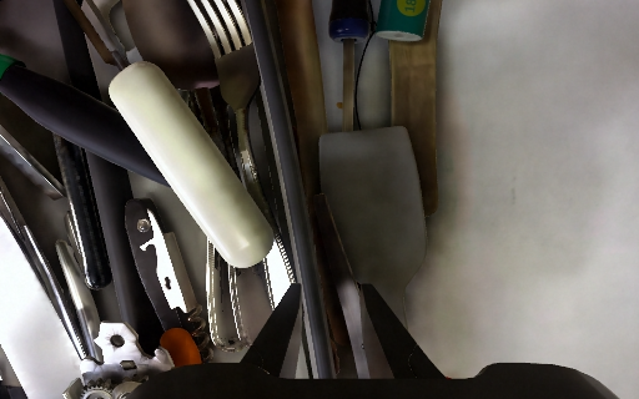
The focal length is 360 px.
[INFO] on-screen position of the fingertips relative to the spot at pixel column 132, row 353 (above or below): above
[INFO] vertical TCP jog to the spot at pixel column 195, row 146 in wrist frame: 0.04 metres up
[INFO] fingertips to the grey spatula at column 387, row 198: 0.03 metres to the right, 0.00 metres up, 0.07 metres forward
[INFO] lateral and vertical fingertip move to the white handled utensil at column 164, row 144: 0.08 metres to the left, 0.04 metres up
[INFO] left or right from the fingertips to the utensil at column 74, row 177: left
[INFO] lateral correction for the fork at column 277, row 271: left
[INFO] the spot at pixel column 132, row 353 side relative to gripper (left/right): left
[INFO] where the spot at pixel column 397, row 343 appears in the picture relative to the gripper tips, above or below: below
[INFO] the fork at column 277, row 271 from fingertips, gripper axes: 0.03 metres to the left, 0.03 metres down, 0.05 metres forward
